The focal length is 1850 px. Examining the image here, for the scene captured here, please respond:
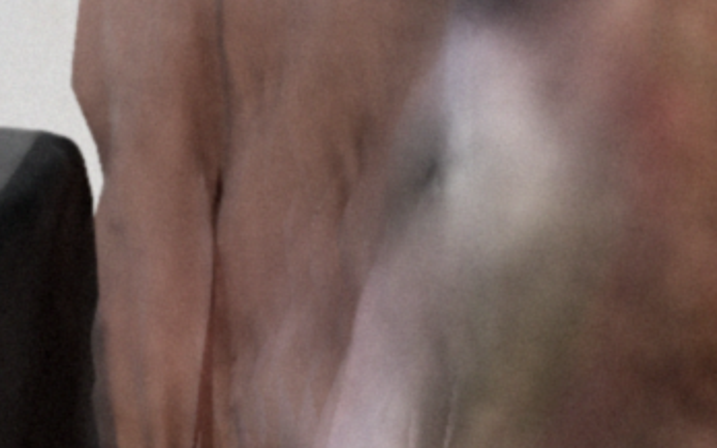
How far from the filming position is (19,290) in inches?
3.29

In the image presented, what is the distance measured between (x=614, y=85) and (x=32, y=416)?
0.03 meters

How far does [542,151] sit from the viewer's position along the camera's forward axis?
0.07 m

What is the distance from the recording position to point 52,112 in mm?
260

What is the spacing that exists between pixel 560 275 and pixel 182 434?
0.77 inches

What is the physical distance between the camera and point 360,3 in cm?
8.0

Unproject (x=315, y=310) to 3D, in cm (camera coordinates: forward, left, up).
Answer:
(7.7, 0.2, -0.4)

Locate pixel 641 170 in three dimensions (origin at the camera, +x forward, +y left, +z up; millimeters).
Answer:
(71, -11, 2)

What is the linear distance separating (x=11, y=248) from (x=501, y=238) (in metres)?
0.02

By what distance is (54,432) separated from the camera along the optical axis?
0.09m

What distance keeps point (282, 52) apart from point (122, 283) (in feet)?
0.04

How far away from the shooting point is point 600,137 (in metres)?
0.07

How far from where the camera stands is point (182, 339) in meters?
0.08

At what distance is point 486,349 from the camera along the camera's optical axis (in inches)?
2.72

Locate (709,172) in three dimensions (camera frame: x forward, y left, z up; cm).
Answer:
(7.3, -1.4, 0.2)

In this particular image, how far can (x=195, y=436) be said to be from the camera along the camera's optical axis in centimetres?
7.9
